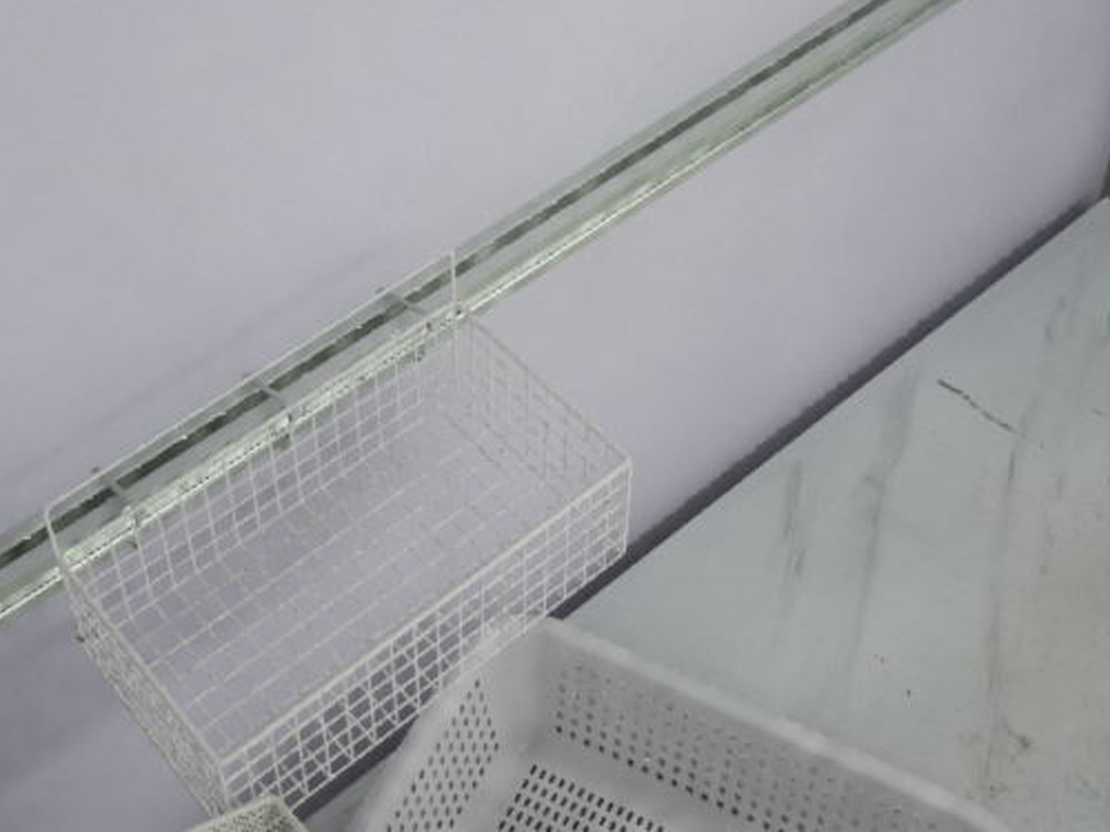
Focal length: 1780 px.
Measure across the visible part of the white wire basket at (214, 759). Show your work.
Actual span ≈ 27.5 cm
Edges: (117, 696), (539, 375)
Apparent span = √((539 - 117)² + (696 - 375)²) = 530 px
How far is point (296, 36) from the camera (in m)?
0.867
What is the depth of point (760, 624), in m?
1.280
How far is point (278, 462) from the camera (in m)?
1.032
